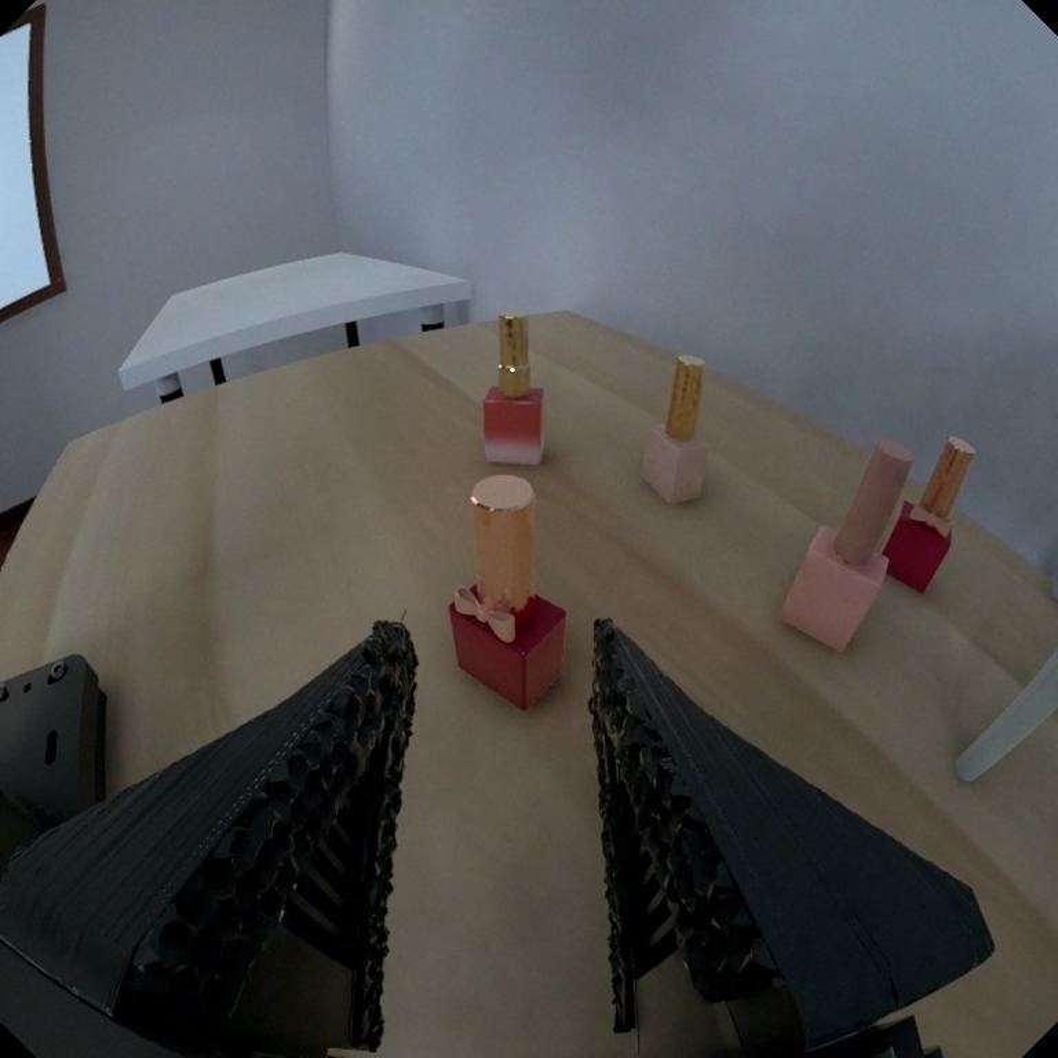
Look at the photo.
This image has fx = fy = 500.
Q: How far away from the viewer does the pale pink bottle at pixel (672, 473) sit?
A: 9.5in
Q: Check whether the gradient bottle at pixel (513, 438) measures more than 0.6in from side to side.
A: yes
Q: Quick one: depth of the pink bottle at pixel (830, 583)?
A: 6.4in
